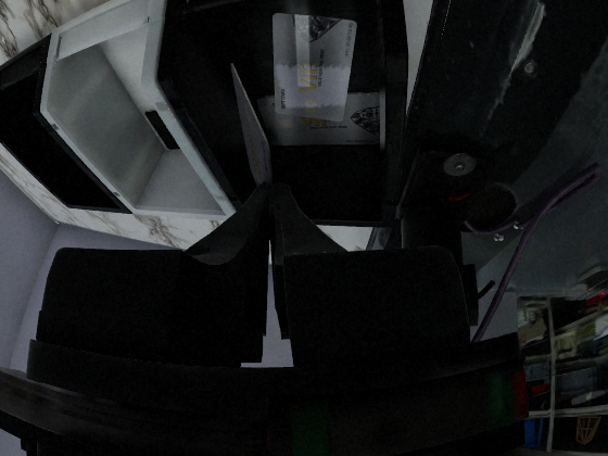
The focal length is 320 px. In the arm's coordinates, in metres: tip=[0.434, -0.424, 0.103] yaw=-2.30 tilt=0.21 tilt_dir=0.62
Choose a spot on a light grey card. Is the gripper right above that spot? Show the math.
Light grey card: pixel (312, 88)
Going straight down, the gripper lands at: (307, 52)
Offset right in the picture ≈ 0.004 m
Offset up in the picture ≈ -0.030 m
Picture right, in the arm's axes = (cos(yaw), sin(yaw)) = (cos(-2.30), sin(-2.30)) = (-0.666, -0.746)
Picture up, in the arm's axes = (-sin(yaw), cos(yaw)) = (0.746, -0.666)
Move = offset right * picture right + offset up * picture up = 0.004 * (-0.666, -0.746) + (-0.030) * (0.746, -0.666) = (-0.025, 0.017) m
Goal = tip + move = (0.434, -0.424) + (-0.025, 0.017) = (0.409, -0.407) m
Distance to move = sqrt((-0.025)^2 + 0.017^2) = 0.030 m
Lined up (within 0.02 m)? 0.030 >= 0.02, so no
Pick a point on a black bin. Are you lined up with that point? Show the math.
Black bin: pixel (13, 115)
Going straight down, the gripper lands at: (307, 52)
Offset right in the picture ≈ -0.294 m
Offset up in the picture ≈ -0.031 m
Picture right, in the arm's axes = (cos(yaw), sin(yaw)) = (cos(-2.30), sin(-2.30)) = (-0.666, -0.746)
Picture up, in the arm's axes = (-sin(yaw), cos(yaw)) = (0.746, -0.666)
Move = offset right * picture right + offset up * picture up = -0.294 * (-0.666, -0.746) + (-0.031) * (0.746, -0.666) = (0.173, 0.240) m
Goal = tip + move = (0.434, -0.424) + (0.173, 0.240) = (0.607, -0.184) m
Distance to move = sqrt(0.173^2 + 0.240^2) = 0.296 m
Lined up (within 0.02 m)? 0.296 >= 0.02, so no
